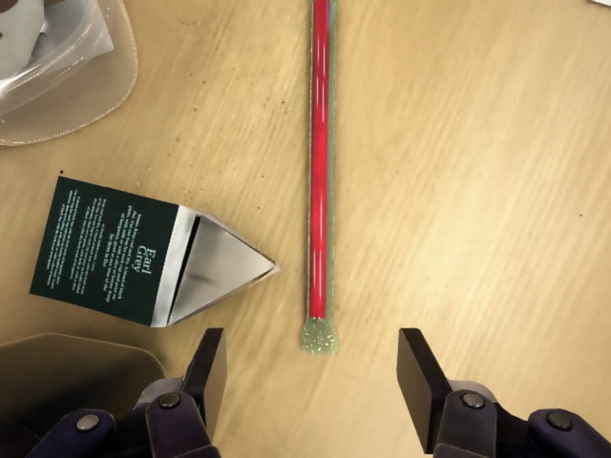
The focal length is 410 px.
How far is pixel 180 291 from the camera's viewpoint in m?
0.232

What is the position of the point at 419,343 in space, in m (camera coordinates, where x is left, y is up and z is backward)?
(-0.037, -0.038, -0.138)

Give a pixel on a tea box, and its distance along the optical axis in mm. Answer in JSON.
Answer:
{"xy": [138, 272], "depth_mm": 230}

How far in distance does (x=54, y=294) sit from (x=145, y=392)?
146 millimetres

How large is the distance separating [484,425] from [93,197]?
0.218 meters

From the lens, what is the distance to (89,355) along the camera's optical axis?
0.238m

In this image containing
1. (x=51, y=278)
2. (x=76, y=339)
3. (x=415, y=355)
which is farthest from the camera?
(x=76, y=339)

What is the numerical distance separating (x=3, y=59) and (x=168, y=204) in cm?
16.2

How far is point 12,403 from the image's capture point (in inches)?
6.40

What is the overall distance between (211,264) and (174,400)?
0.134 m

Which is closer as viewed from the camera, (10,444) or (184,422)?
(184,422)

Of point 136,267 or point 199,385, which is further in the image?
point 136,267

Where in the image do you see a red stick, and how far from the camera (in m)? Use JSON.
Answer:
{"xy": [320, 202], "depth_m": 0.283}

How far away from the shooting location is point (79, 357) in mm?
232

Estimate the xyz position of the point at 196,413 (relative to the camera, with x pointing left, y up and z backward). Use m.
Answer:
(0.027, -0.045, -0.101)

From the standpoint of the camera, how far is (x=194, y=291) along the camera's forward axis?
9.13 inches

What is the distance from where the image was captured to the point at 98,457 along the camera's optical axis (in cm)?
9.5

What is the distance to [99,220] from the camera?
230mm

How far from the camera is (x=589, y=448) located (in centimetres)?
9.3
